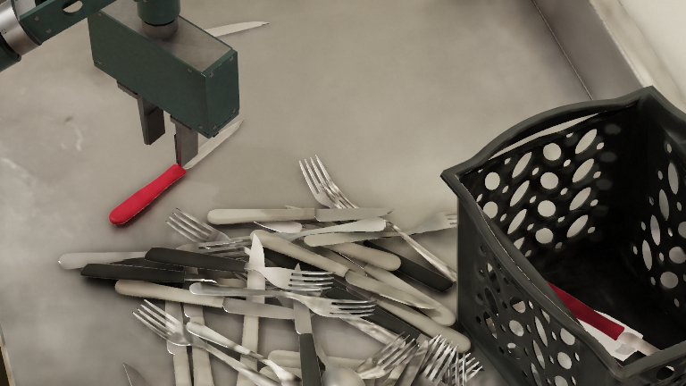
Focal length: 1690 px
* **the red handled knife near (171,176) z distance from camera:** 170 cm
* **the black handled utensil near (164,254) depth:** 161 cm
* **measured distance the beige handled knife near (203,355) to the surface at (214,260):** 10 cm
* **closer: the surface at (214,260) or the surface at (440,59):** The surface at (214,260)
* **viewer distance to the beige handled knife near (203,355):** 155 cm
